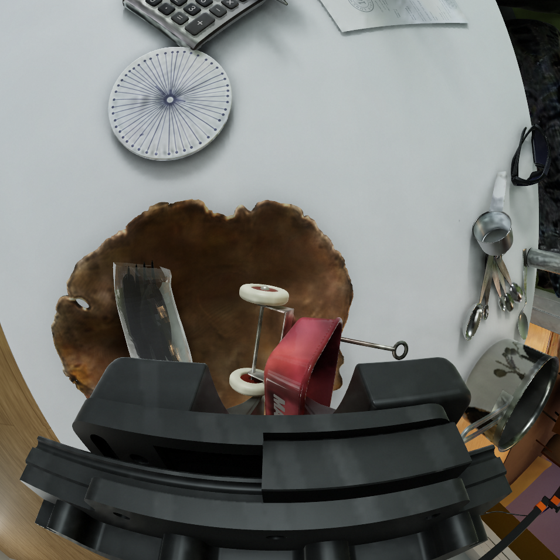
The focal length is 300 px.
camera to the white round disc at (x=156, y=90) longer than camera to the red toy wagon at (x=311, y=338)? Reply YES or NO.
YES
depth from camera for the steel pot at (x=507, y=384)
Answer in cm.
30.5 centimetres
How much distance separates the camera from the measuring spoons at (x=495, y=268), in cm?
33.9 centimetres
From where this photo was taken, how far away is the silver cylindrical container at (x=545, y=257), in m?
0.332 metres
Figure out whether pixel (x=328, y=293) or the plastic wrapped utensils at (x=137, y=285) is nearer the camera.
the plastic wrapped utensils at (x=137, y=285)
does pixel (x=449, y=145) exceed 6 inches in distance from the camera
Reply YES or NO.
YES
